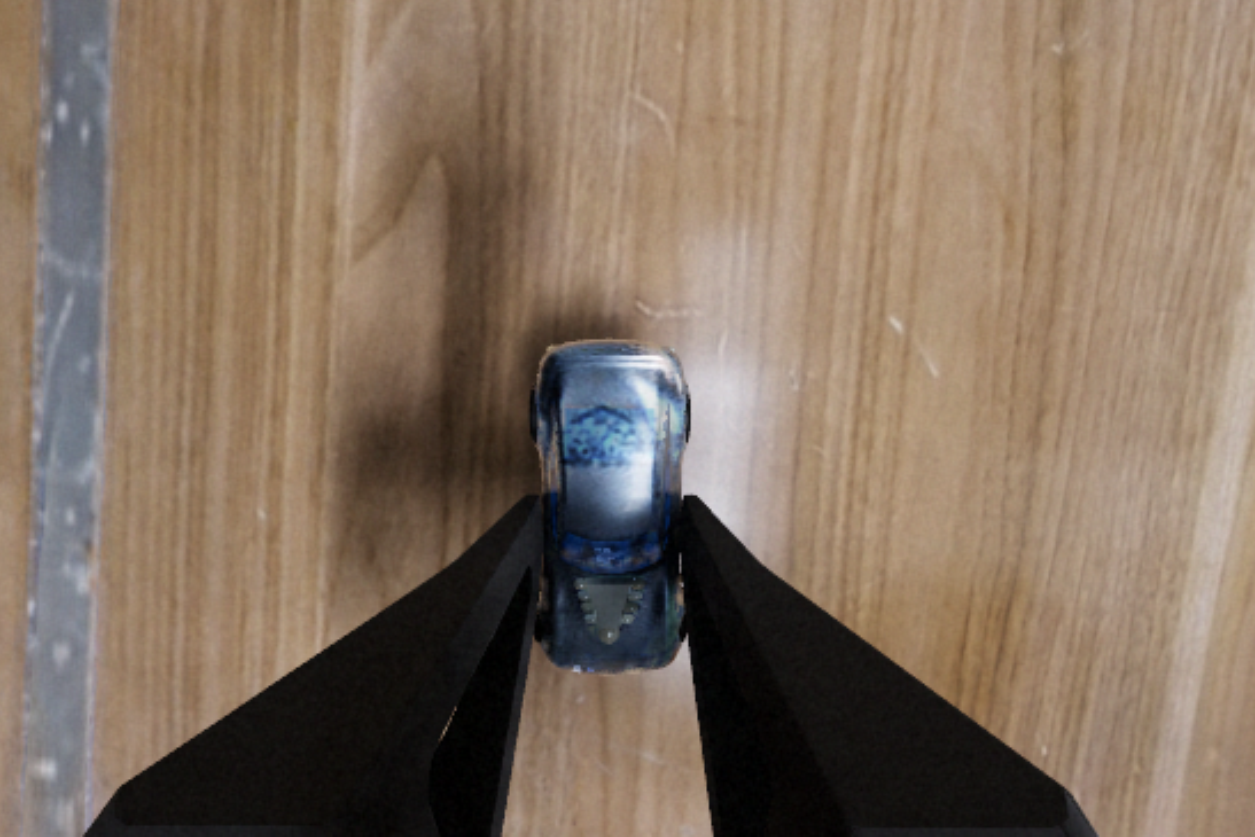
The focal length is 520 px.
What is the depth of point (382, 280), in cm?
15.4
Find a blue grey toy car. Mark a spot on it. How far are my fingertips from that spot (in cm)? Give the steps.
Where the fingertips would meet: pixel (611, 518), depth ≈ 11.5 cm
Blue grey toy car: pixel (588, 615), depth ≈ 11.0 cm
Forward = object depth − fingertip depth = 11.0 − 11.5 = -0.5 cm
Right of the fingertips ≈ -0.5 cm
Down from the fingertips ≈ 2.0 cm
Straight-line distance = √(forward² + right² + down²) = √((-0.5)² + (-0.5)² + 2.0²) = 2.1 cm
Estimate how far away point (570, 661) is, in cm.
11.4
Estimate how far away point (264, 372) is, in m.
0.155
